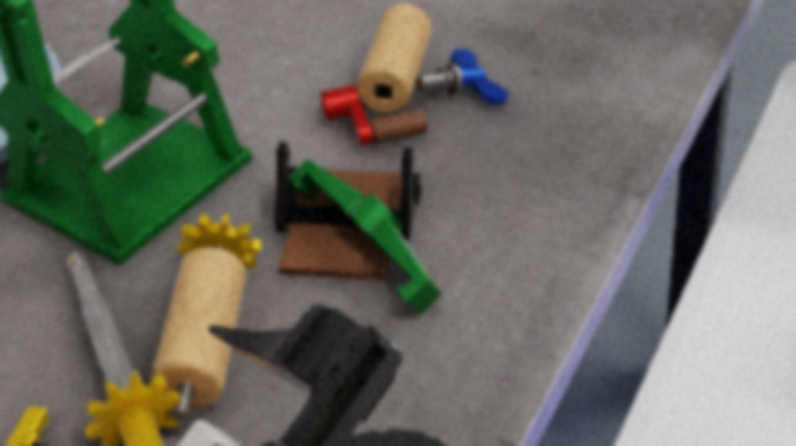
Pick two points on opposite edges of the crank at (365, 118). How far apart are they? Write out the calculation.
Real size: about 7.2 cm
Edge pixels: (321, 103), (413, 135)
Size in pixels = sqrt((413 - 321)^2 + (135 - 103)^2) = 97 px
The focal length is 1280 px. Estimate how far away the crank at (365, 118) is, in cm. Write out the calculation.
Depth = focal length * real size / size in pixels = 1280 * 7.2 / 97 = 95.0 cm
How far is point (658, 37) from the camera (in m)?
1.002
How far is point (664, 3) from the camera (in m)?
1.042
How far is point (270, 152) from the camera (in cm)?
90.9
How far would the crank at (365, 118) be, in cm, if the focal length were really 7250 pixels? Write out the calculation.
Depth = focal length * real size / size in pixels = 7250 * 7.2 / 97 = 538.1 cm
